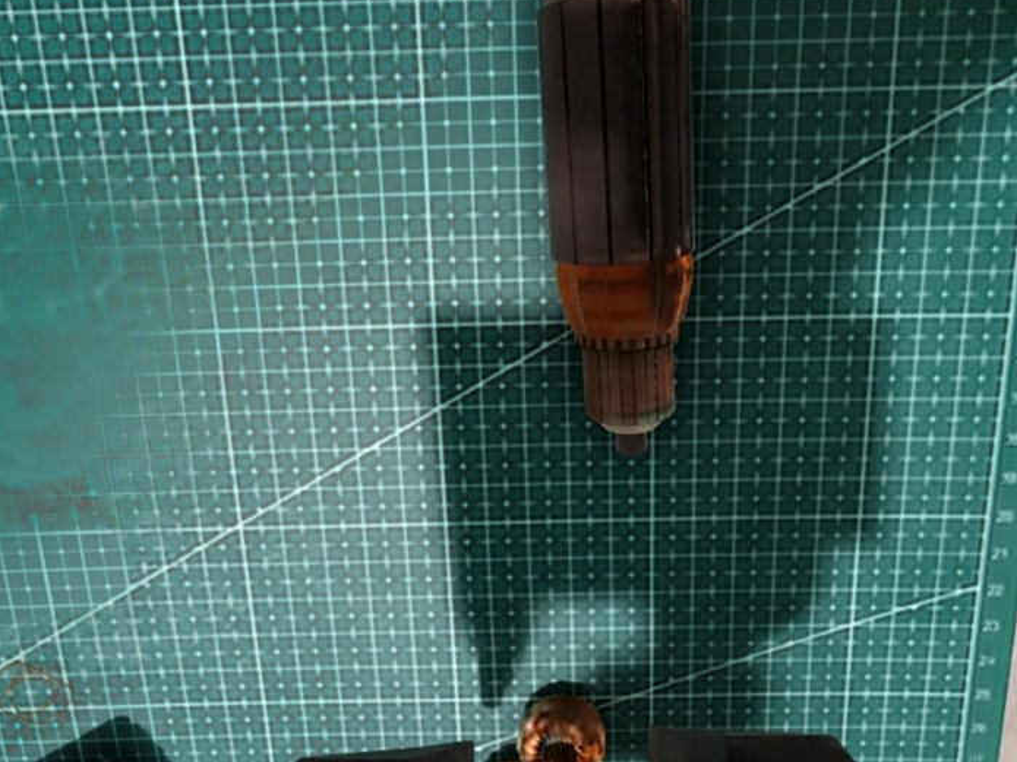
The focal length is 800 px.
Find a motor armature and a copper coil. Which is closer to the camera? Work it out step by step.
Motor armature: at (600, 231), depth: about 14.9 cm
Copper coil: at (586, 723), depth: about 19.7 cm
Depths: 14.9 < 19.7
Closer to the camera: motor armature
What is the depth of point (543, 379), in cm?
18.6
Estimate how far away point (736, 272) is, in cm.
18.0
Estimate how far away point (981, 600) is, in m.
0.198
